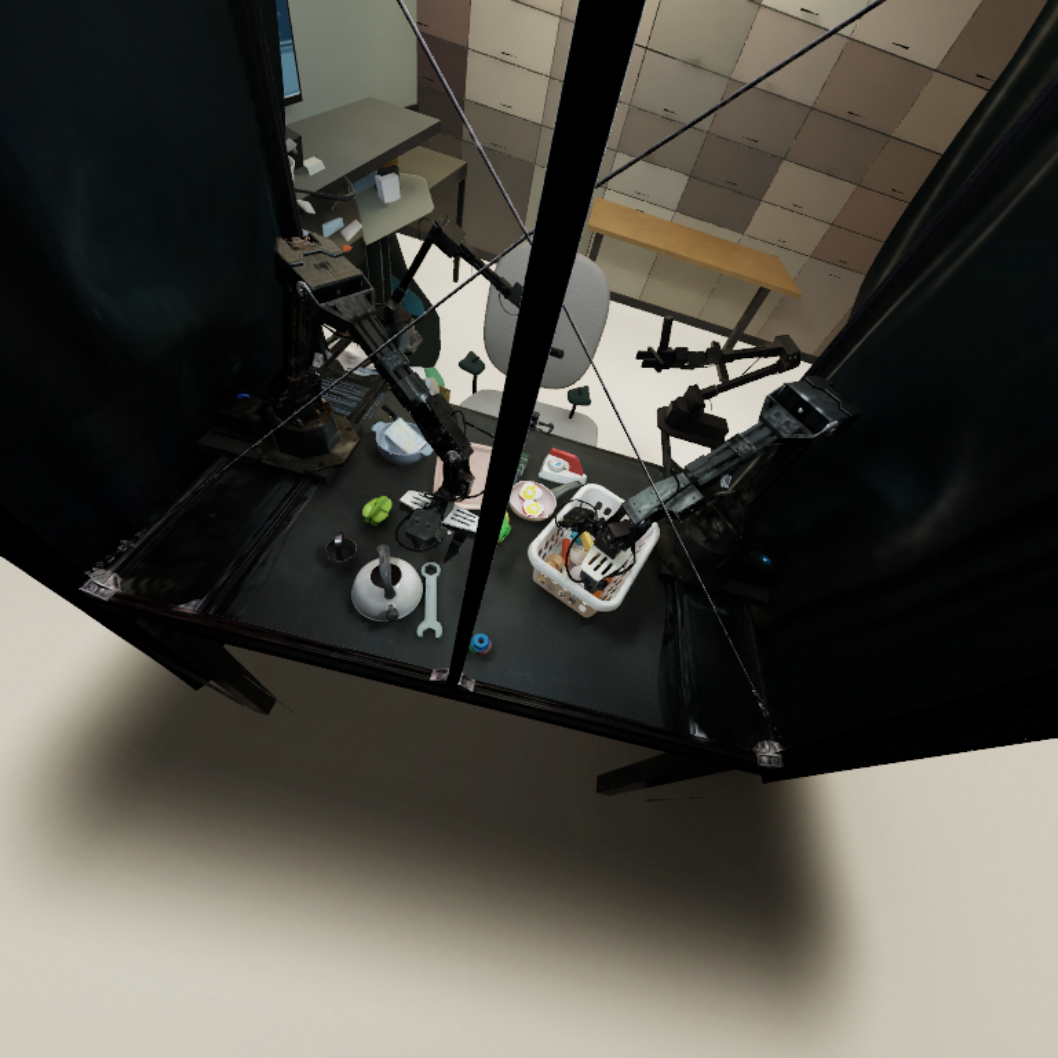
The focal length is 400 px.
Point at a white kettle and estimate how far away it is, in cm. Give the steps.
Position in the image: (378, 595)
Edge pixels: (366, 618), (407, 562)
Span in pixels = √((407 - 366)² + (618 - 562)²) = 69 px
Real span ≈ 12.0 cm
Depth = focal length · real span / span in pixels = 400 · 12.0 / 69 = 69.6 cm
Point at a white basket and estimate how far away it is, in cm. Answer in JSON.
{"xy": [590, 601], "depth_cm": 72.7}
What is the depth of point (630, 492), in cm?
109.0
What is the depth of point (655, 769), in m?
1.000
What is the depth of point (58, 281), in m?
0.523
